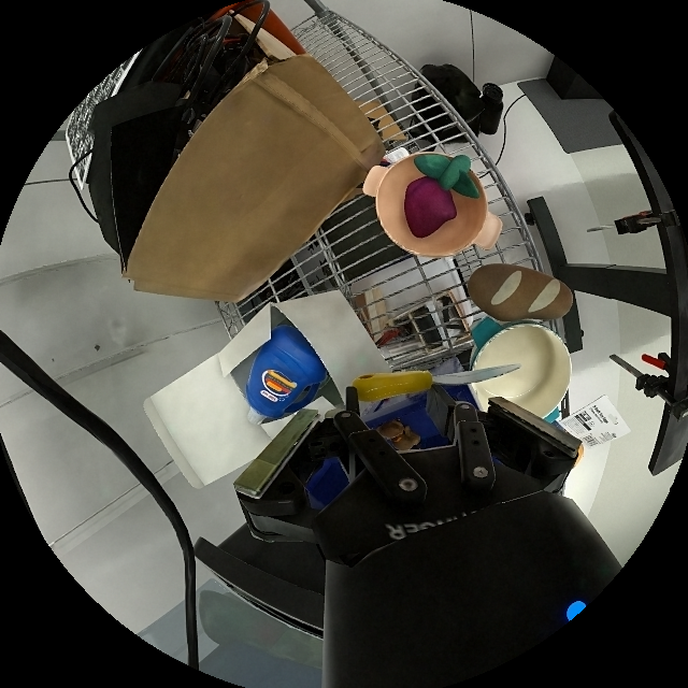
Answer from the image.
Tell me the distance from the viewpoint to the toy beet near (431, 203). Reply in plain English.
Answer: Roughly 213 mm from the viewpoint.
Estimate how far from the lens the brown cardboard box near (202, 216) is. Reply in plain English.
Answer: Looks like 211 mm.
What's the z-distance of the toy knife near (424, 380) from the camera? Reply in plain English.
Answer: Maybe 156 mm.
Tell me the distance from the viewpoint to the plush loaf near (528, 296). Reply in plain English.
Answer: 188 mm from the camera.
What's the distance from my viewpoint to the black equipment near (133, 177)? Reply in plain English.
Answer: Somewhere near 123 mm.
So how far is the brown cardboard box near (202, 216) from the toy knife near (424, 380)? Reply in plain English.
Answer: Roughly 267 mm.
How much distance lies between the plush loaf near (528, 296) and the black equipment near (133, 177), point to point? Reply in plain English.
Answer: About 381 mm.
